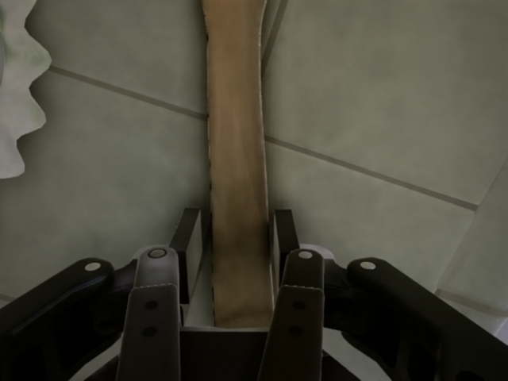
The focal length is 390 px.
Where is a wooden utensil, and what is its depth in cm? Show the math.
Position in the image: (245, 210)
Endpoints: (209, 164), (265, 163)
Apparent size = √((265 - 209)² + (164 - 163)²) = 56 px
Real size ≈ 2.2 cm
Distance from the camera = focal length × real size / apparent size = 390 × 2.2 / 56 = 15.3 cm
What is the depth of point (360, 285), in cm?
11.2
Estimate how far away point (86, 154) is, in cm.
16.0
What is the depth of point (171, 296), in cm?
9.7
